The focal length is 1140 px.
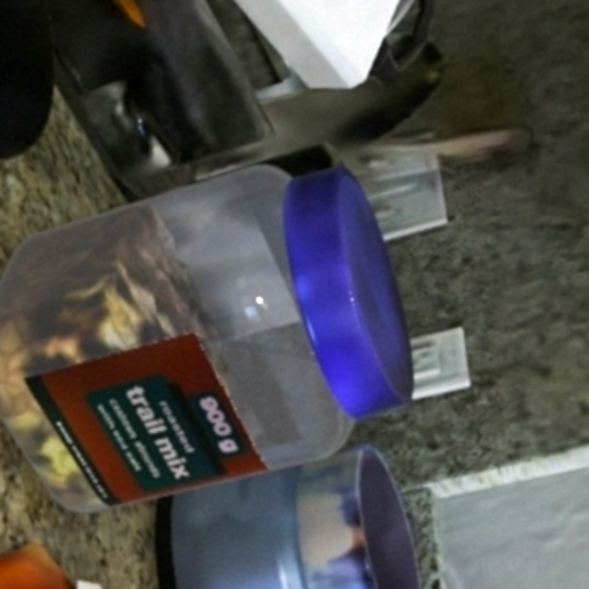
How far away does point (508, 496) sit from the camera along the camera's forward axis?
882mm

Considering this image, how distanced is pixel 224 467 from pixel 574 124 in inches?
29.31

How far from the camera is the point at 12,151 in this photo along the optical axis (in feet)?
1.434

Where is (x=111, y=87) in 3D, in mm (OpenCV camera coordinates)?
(-137, -154, 847)

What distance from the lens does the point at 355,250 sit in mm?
499

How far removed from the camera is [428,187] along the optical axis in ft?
3.782

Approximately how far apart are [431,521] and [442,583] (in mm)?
49

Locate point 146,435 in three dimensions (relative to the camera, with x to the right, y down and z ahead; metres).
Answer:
(-0.065, 0.062, 0.505)

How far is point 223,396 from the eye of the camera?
489mm

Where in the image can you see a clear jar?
[192,389]

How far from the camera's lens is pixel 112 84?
848 millimetres

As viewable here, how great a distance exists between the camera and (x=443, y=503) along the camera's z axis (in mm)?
899

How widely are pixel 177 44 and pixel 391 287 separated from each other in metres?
0.352

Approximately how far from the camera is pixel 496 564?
2.766 ft
